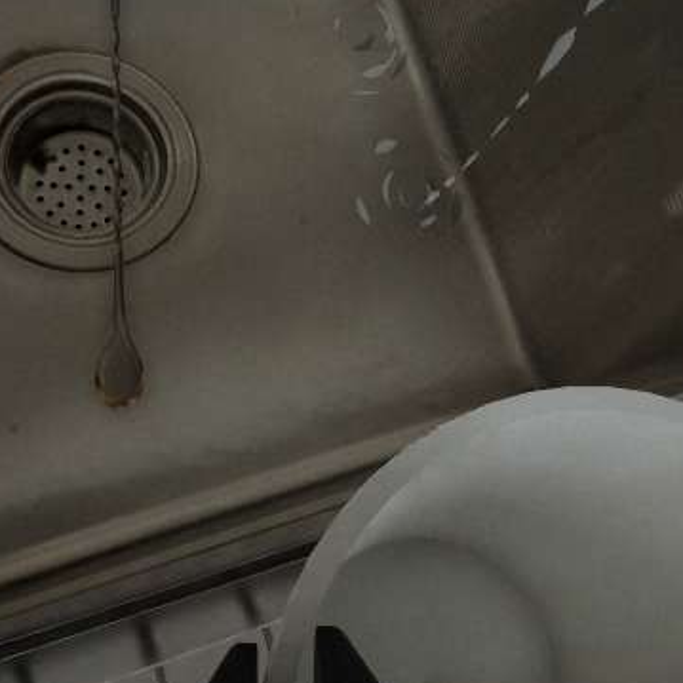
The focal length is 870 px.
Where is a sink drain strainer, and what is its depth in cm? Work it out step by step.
Pixel: (86, 113)
Edges: (58, 93), (58, 231)
Size in pixels = 231 − 93 = 138 px
Real size ≈ 6.6 cm
Distance from the camera = focal length × real size ÷ size in pixels = 870 × 6.6 ÷ 138 = 41.6 cm
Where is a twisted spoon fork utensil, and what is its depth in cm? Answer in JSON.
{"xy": [111, 379], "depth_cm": 39.0}
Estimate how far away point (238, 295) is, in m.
0.41
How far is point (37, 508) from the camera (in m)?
0.38
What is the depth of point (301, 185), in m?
0.43
